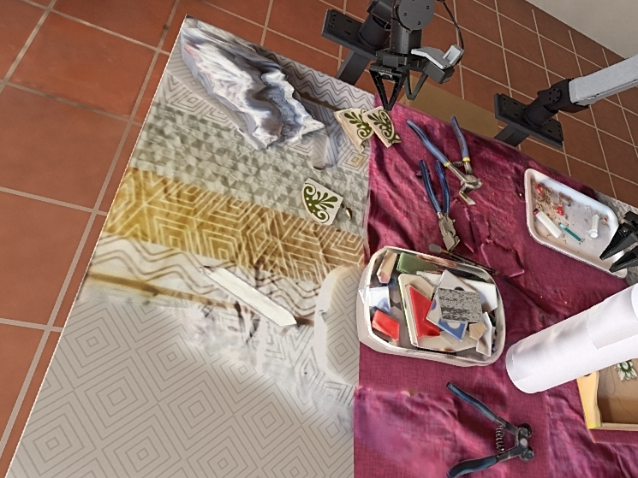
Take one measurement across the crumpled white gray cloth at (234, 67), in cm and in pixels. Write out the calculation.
Real size ~ 26.3 cm
Endpoints: (194, 28), (303, 135)
Apparent size = sqrt((303 - 194)**2 + (135 - 28)**2) = 153 px
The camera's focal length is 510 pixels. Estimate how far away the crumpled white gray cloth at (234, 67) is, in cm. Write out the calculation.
Depth = focal length * real size / apparent size = 510 * 26.3 / 153 = 87.7 cm
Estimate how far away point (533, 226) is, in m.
1.076
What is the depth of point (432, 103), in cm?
163.4
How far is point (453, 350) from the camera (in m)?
0.769
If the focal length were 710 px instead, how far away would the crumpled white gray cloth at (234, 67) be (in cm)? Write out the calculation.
Depth = focal length * real size / apparent size = 710 * 26.3 / 153 = 122.0 cm
